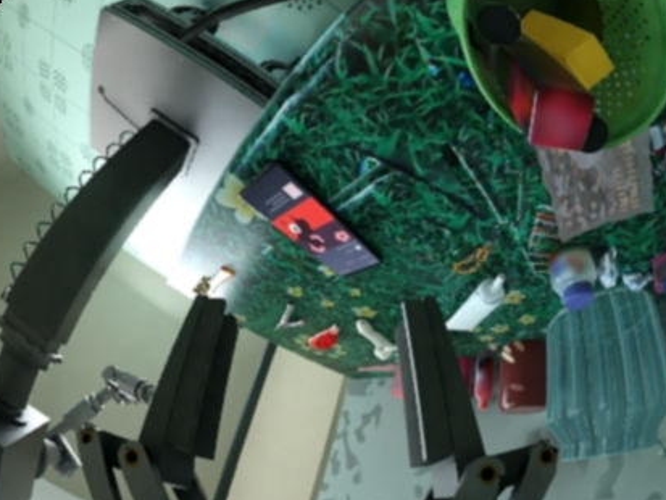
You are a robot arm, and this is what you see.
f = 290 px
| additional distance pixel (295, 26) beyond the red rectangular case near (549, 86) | 684 mm |
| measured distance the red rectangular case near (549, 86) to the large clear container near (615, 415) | 350 mm |
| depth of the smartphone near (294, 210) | 294 mm |
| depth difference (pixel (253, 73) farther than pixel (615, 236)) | 397 mm |
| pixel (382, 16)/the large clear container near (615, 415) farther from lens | the large clear container near (615, 415) |
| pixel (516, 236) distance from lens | 249 mm |
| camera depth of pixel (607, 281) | 228 mm |
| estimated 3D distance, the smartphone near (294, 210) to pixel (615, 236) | 340 mm |
